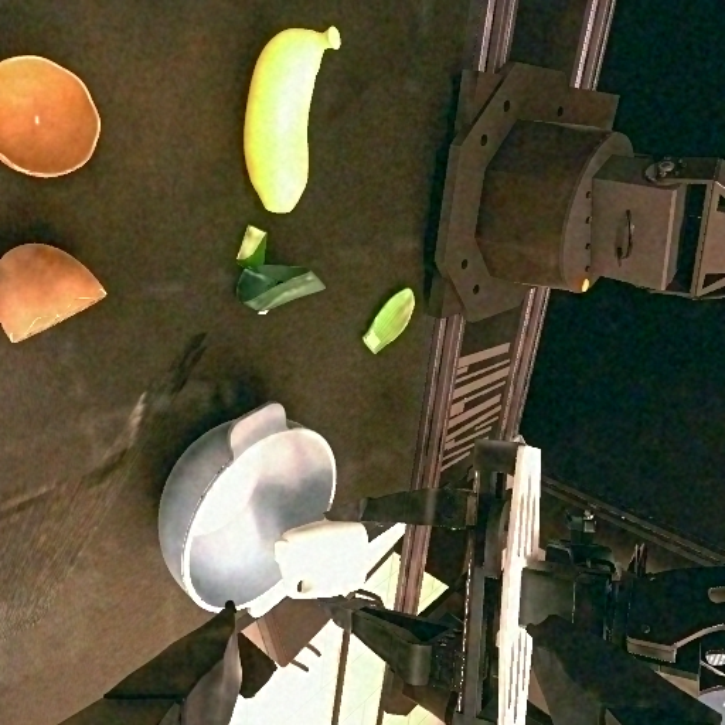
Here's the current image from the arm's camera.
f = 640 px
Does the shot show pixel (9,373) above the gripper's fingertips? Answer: Yes.
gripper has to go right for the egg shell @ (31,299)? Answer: no
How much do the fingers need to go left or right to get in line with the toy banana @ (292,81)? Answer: Around 1.5 in to the left.
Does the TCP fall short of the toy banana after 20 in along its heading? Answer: no
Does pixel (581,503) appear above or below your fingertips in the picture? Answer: In the picture, pixel (581,503) is above the fingertips.
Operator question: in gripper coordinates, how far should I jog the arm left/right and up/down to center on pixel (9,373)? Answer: You'd move 6.5 in to the left and 1.0 in down.
